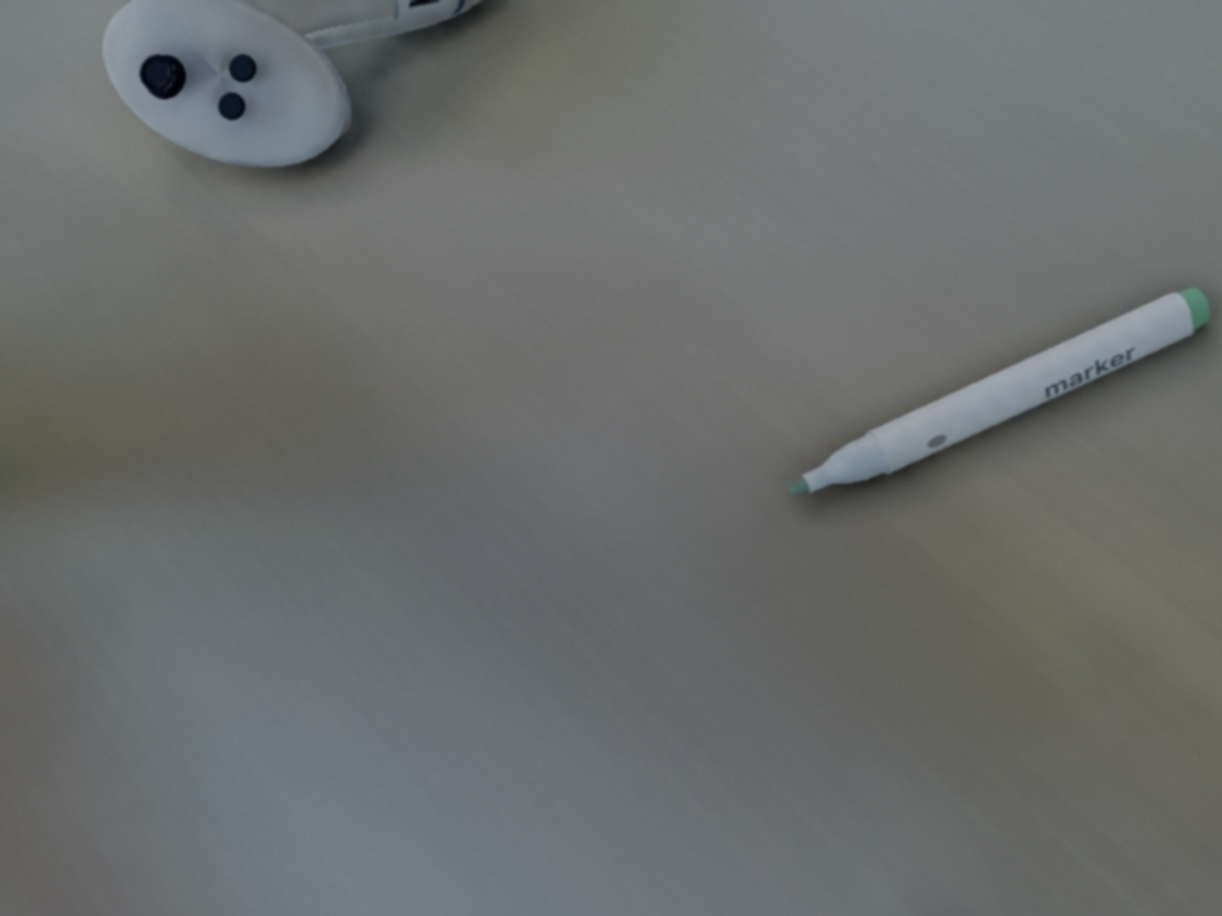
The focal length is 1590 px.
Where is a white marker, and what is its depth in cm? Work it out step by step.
Location: (929, 437)
Endpoints: (790, 493), (1207, 302)
Apparent span = sqrt((1207 - 790)**2 + (493 - 302)**2) = 459 px
Actual span ~ 11.9 cm
Distance = focal length * actual span / apparent span = 1590 * 11.9 / 459 = 41.2 cm
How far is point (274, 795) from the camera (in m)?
0.408
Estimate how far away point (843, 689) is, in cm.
39.0
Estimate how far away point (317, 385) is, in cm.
47.4
